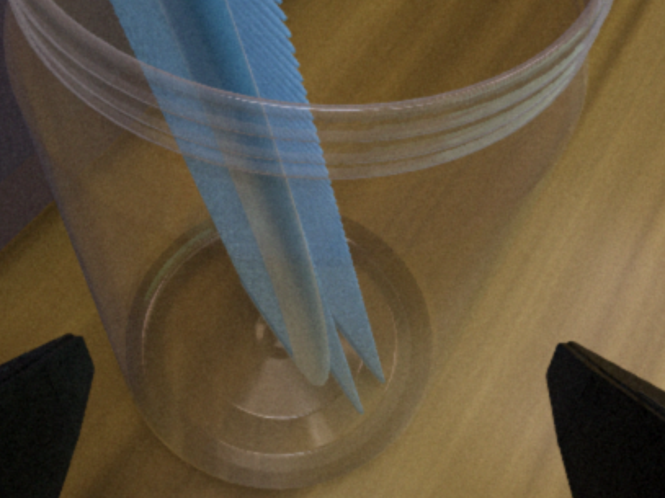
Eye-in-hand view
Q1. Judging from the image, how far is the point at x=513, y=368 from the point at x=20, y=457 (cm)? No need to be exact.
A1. 16 centimetres

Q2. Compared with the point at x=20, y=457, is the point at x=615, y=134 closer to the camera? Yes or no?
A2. No

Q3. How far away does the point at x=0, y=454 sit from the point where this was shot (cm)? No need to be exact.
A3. 11 centimetres

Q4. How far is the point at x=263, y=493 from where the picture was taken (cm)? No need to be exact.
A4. 21 centimetres

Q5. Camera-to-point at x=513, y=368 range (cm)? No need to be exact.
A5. 24 centimetres

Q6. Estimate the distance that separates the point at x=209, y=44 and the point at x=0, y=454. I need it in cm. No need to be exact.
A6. 7 centimetres

